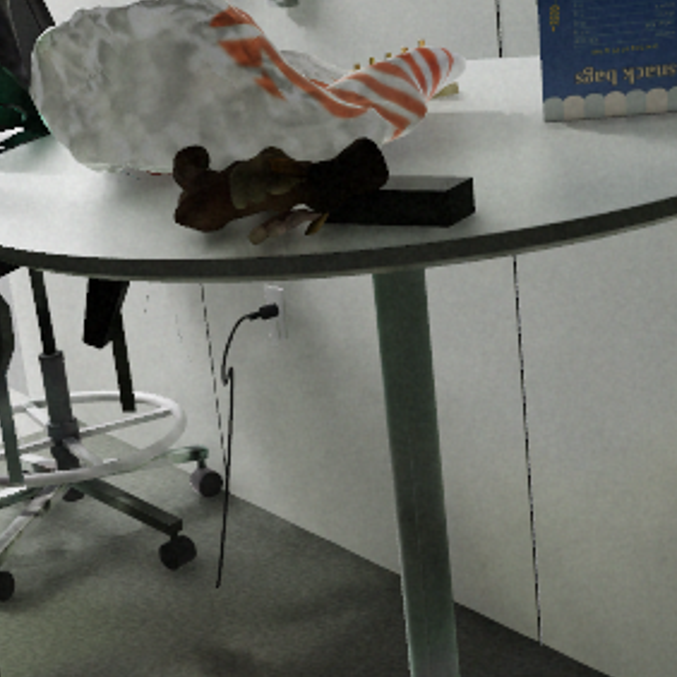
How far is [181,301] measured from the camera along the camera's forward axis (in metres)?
3.72

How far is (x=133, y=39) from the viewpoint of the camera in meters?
1.68

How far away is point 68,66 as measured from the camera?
1721 mm

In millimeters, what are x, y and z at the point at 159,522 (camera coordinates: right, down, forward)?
(-352, 361, 3397)

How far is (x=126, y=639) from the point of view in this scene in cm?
314.1

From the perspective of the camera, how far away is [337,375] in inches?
129.37

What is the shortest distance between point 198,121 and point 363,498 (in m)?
1.74

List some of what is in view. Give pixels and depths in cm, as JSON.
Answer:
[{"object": "wheeled seat", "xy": [58, 423], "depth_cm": 352.5}]

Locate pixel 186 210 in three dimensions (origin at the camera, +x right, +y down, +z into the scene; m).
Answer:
(-0.129, -0.109, 1.472)

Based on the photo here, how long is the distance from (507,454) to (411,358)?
1.08 meters

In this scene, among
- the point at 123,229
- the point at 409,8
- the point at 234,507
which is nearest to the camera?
the point at 123,229

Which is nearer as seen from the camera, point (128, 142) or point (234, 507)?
point (128, 142)

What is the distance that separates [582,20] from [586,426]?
1.09m

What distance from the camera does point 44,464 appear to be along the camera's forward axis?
144.57 inches

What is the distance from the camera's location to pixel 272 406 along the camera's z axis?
3516 millimetres

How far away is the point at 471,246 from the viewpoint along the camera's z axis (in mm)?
1397

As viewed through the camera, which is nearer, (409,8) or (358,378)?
(409,8)

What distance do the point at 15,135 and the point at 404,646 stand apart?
1297 millimetres
